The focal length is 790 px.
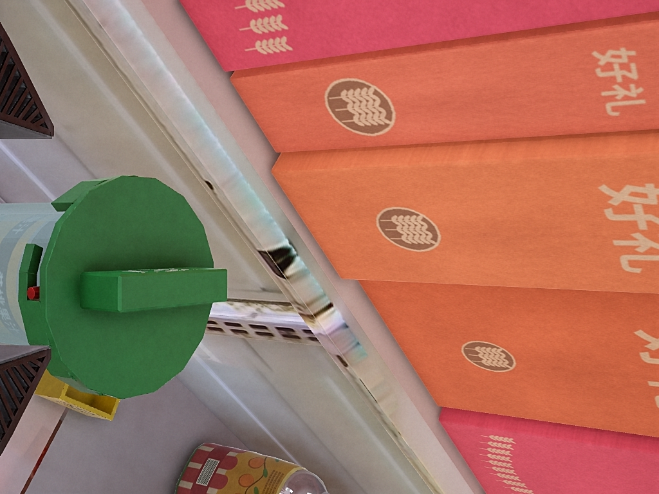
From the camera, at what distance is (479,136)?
48.3cm

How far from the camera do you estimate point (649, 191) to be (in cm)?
44.5

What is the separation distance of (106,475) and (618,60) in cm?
54.3

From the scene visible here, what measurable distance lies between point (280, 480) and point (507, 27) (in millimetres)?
466

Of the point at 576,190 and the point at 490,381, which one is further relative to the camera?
the point at 490,381

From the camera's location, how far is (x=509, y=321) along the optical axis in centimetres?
63.2

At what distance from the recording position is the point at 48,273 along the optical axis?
0.939 ft

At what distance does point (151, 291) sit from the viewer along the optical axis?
299 millimetres

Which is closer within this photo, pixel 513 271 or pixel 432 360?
pixel 513 271

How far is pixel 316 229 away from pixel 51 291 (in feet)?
1.089

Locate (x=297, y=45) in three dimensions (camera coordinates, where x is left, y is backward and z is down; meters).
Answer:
(0.019, -0.481, -0.123)

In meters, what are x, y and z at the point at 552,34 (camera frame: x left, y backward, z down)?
(-0.116, -0.408, -0.110)

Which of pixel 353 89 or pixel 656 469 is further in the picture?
pixel 656 469

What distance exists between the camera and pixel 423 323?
2.247 feet

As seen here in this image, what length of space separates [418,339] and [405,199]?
0.700 feet

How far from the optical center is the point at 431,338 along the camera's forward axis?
27.55 inches

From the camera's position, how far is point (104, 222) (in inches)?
12.10

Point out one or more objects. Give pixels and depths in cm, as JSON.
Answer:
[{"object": "lid", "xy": [129, 251], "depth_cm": 31.8}]
